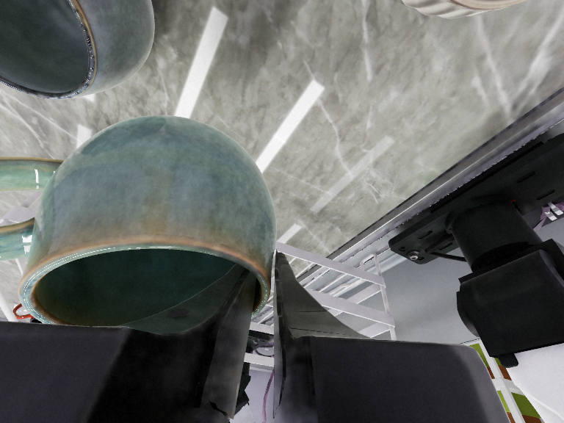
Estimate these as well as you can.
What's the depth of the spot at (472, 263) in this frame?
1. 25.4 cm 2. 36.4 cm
1
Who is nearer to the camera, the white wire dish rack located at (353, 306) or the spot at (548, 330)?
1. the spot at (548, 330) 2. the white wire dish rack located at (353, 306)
1
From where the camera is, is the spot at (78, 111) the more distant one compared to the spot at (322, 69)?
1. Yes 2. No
1
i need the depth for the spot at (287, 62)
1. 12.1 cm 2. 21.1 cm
2
